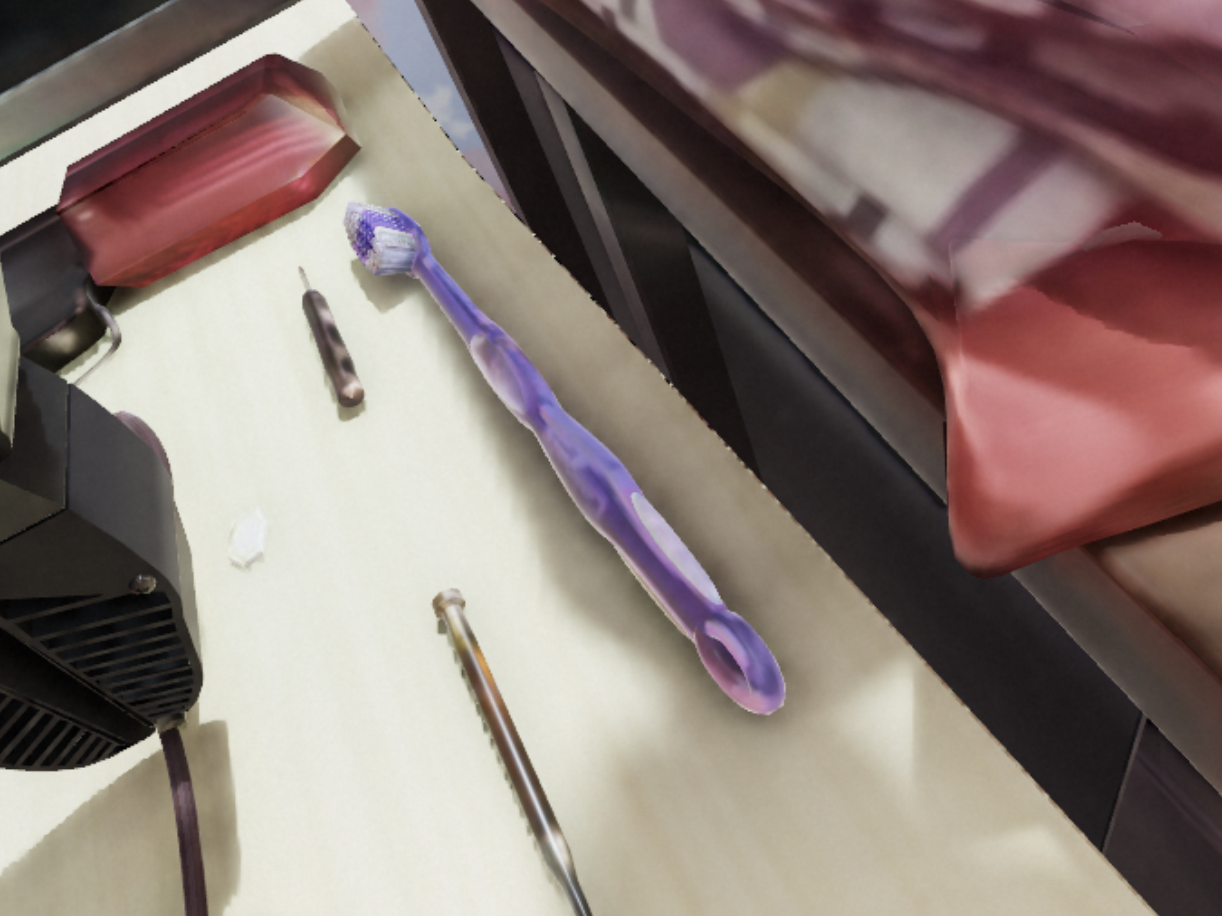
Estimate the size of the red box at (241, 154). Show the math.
Actual size ≈ 10.1 cm
Opposite edges: (76, 247), (340, 99)
Size in the image = √((340 - 76)² + (247 - 99)²) = 303 px
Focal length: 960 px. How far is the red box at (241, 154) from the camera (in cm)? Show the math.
Distance = focal length · actual size / size in the image = 960 · 10.1 / 303 = 32.0 cm
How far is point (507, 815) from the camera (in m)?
0.174
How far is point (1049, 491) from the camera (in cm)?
12.4
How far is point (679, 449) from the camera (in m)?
0.213
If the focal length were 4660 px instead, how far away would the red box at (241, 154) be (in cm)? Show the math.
Distance = focal length · actual size / size in the image = 4660 · 10.1 / 303 = 155.3 cm
